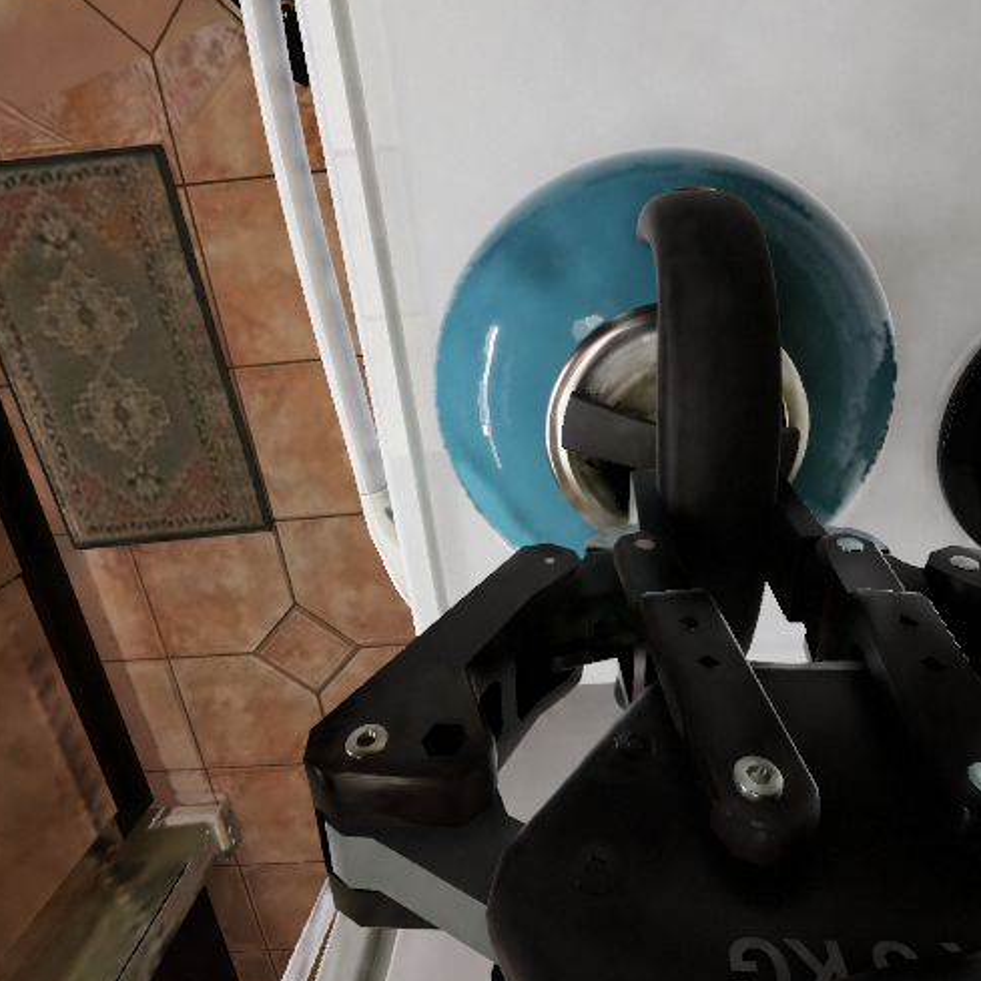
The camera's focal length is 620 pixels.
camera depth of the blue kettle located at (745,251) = 0.15 meters.
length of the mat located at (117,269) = 0.80 meters.
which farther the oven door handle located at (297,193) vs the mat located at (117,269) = The mat.
